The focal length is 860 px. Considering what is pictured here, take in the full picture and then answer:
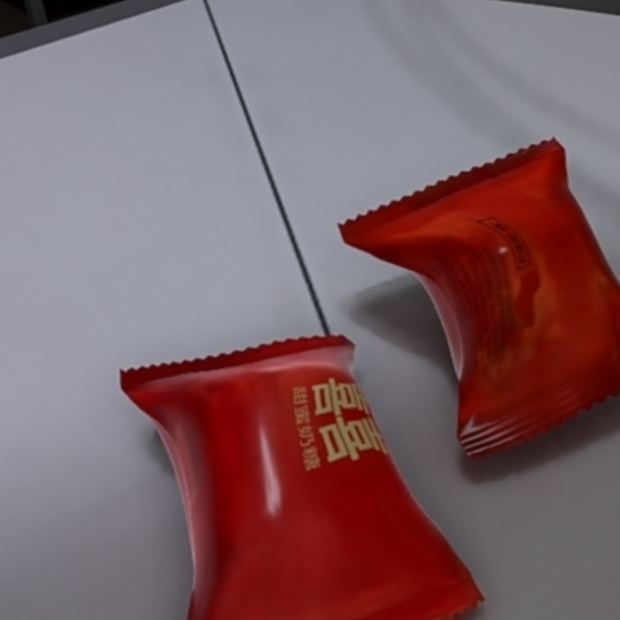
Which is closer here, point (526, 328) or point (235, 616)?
point (235, 616)

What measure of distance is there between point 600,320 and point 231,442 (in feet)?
0.229

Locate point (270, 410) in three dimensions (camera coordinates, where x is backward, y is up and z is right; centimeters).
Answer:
(-13.0, -1.5, -0.6)

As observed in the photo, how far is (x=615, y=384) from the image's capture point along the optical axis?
15.0cm

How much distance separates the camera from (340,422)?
13.4cm

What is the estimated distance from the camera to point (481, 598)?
0.130 metres

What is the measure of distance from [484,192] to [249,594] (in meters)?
0.092

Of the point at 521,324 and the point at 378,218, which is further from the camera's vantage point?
the point at 378,218

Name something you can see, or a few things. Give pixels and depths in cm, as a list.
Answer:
- red snack packet (491, 223): 15.3 cm

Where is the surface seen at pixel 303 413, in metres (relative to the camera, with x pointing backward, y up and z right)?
(-0.131, -0.016, -0.001)

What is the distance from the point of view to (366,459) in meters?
0.131

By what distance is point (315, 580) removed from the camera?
123 mm

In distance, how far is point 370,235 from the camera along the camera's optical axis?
171 millimetres

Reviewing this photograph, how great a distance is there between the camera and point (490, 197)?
0.547 feet

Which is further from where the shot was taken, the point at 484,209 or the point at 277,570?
the point at 484,209

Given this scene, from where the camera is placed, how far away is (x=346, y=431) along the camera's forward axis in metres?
0.133

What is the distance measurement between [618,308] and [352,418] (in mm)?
54
